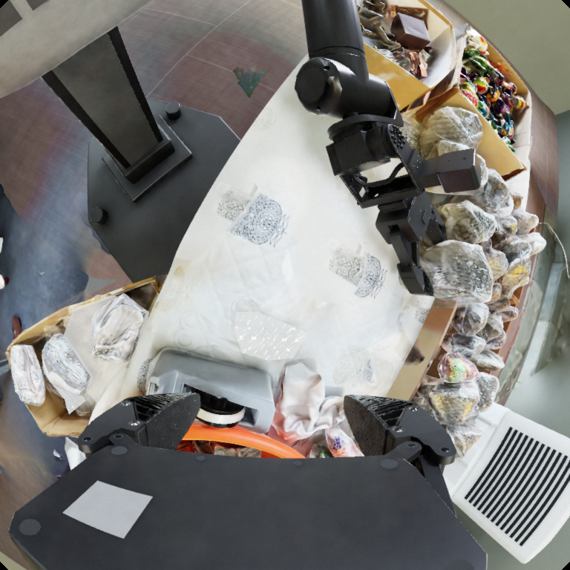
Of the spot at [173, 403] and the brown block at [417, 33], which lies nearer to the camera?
The spot at [173, 403].
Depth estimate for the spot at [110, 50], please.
26.6 cm.
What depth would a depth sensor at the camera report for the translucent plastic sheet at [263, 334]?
44.1 cm.
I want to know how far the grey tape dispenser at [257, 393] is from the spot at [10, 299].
148.1 cm.
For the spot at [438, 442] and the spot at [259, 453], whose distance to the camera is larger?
The spot at [259, 453].
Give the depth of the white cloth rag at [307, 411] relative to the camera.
42.5 cm.
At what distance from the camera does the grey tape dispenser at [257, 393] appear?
37.0 cm.
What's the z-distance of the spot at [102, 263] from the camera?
102.1 cm.
